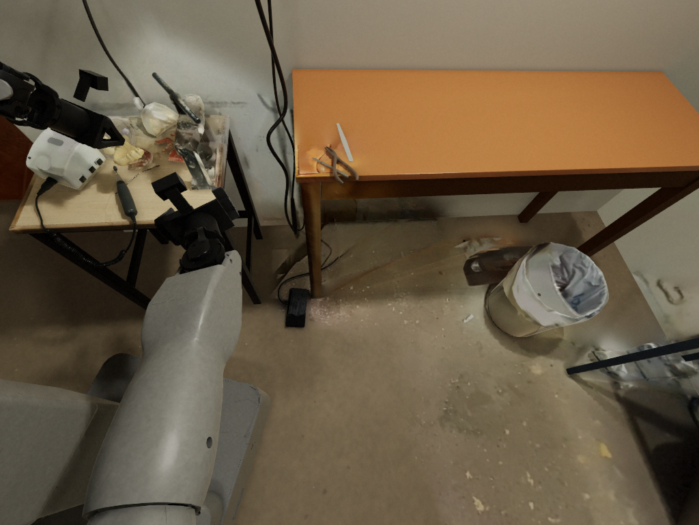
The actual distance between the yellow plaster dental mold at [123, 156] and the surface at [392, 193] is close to 630 mm.
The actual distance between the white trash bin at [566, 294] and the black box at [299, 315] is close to 1060 mm.
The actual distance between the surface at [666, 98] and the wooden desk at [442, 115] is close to 704 mm.
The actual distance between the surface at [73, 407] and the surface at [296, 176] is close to 543 mm.
